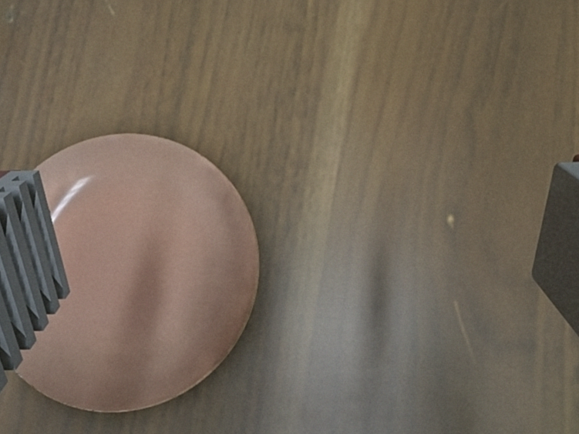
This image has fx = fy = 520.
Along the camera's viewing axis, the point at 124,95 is 21 centimeters out.
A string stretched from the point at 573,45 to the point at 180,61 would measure 16 centimeters.
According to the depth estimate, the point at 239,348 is 19 centimeters from the camera.
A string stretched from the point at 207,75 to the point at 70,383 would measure 13 centimeters.
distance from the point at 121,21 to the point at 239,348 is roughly 14 centimeters
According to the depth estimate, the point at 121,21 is 22 centimeters from the camera.
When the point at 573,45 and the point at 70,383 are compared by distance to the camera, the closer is the point at 70,383.
